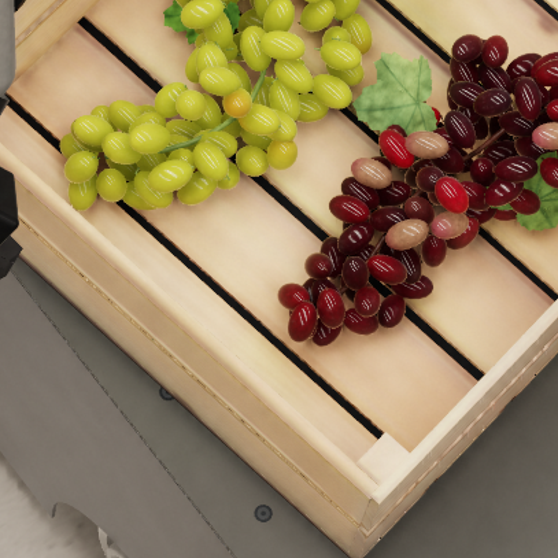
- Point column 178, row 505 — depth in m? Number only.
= 2.42
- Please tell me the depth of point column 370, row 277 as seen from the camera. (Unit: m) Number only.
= 2.43
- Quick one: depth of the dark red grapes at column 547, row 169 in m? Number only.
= 2.38
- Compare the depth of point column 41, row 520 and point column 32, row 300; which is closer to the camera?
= point column 32, row 300
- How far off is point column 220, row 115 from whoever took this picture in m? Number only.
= 2.44
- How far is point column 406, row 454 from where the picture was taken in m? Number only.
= 2.25
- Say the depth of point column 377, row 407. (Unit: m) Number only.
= 2.40
